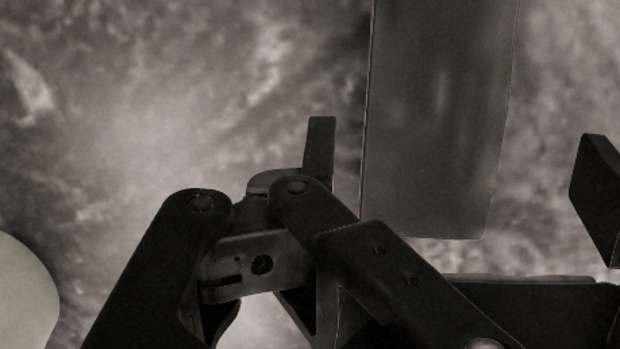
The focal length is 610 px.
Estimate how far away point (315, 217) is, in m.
0.109
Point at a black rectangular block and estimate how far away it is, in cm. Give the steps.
Location: (442, 98)
Edge pixels: (369, 64), (510, 81)
Size in the image = sqrt((510 - 369)**2 + (81 - 64)**2) = 142 px
Actual size ~ 4.9 cm
Distance = focal length * actual size / size in the image = 610 * 4.9 / 142 = 21.0 cm
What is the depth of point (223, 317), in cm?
11.9
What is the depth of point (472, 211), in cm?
23.0
